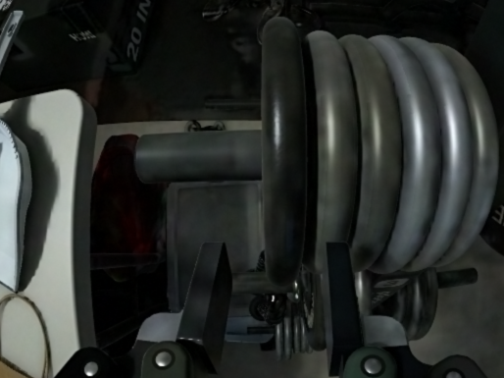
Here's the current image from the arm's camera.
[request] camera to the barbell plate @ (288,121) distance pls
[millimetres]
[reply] Looks like 97 mm.
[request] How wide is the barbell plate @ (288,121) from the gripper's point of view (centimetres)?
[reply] 1.4 cm
